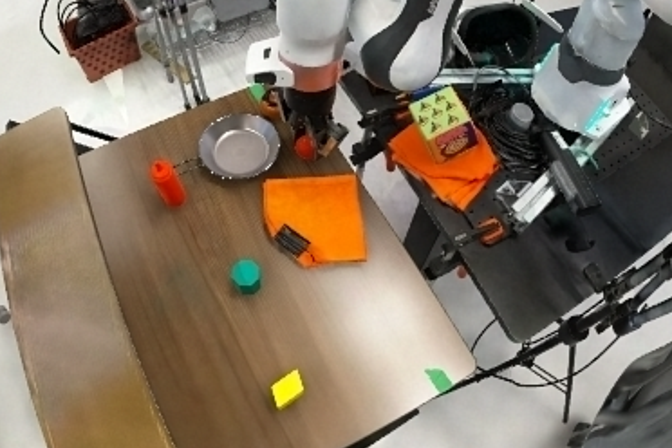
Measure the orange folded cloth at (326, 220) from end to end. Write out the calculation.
Actual size ≈ 14.1 cm
Edges: (267, 224), (361, 218)
Apparent size = √((361 − 267)² + (224 − 218)²) = 94 px
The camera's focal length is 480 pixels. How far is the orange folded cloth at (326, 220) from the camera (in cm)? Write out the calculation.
Distance from the camera = focal length × actual size ÷ apparent size = 480 × 14.1 ÷ 94 = 72.0 cm
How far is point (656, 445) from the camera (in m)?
0.51
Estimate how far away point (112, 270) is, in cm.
69.1
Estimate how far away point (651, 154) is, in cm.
82.4
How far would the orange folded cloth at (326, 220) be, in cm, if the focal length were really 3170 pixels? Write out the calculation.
Distance from the camera = focal length × actual size ÷ apparent size = 3170 × 14.1 ÷ 94 = 475.5 cm
